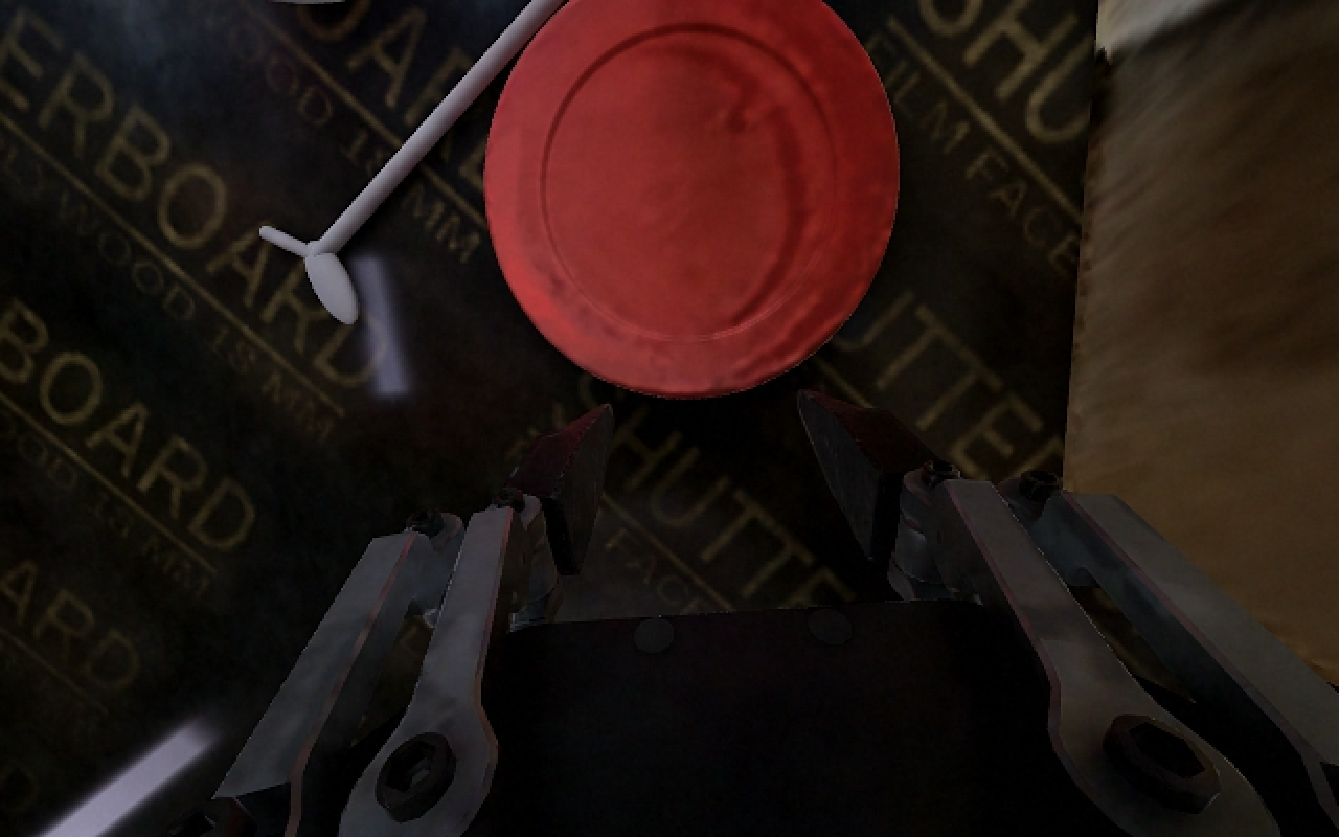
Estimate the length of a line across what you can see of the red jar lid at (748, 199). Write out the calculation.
Physical size ≈ 12.5 cm
Edges: (485, 199), (897, 199)
Apparent size = 897 − 485 = 412 px
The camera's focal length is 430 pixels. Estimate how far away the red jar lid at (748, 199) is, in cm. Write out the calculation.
Distance = focal length × physical size / apparent size = 430 × 12.5 / 412 = 13.0 cm
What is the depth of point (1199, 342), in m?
0.116
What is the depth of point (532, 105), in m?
0.130
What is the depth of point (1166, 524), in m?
0.126
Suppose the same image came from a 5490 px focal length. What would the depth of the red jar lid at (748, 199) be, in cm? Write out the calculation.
Distance = focal length × physical size / apparent size = 5490 × 12.5 / 412 = 166.6 cm
